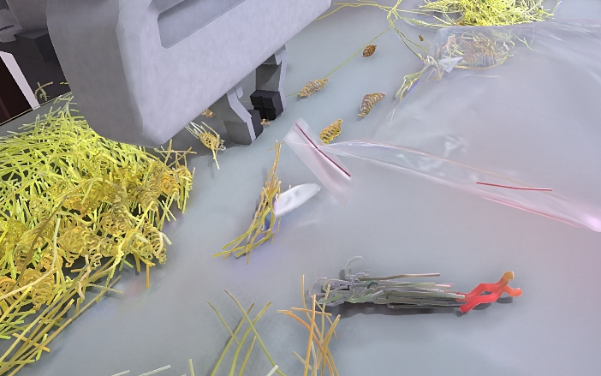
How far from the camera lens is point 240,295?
21.2cm

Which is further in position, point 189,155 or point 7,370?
point 189,155

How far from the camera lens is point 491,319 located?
7.06 inches

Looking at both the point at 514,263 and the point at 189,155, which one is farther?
the point at 189,155

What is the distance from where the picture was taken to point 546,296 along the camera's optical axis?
18.2 centimetres

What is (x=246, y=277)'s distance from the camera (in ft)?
0.721

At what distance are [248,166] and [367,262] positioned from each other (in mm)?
107

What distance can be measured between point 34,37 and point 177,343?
440 millimetres

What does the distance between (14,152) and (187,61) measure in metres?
0.186

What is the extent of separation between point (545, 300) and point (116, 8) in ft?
0.648

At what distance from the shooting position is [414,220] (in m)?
0.227

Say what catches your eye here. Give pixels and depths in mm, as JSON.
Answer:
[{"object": "white scrap", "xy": [285, 202], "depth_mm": 248}, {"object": "large clear plastic bag", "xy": [547, 96], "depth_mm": 254}]

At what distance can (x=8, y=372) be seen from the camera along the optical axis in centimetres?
20.5

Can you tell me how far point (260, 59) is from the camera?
28.3 centimetres

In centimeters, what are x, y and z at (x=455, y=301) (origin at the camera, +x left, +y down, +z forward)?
(-5.8, 4.2, 18.3)

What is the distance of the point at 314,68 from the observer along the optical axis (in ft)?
1.255

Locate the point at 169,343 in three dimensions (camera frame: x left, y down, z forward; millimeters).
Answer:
(51, 60, 200)

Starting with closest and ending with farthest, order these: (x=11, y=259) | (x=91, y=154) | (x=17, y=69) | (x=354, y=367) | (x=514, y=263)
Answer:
(x=354, y=367) < (x=514, y=263) < (x=11, y=259) < (x=91, y=154) < (x=17, y=69)
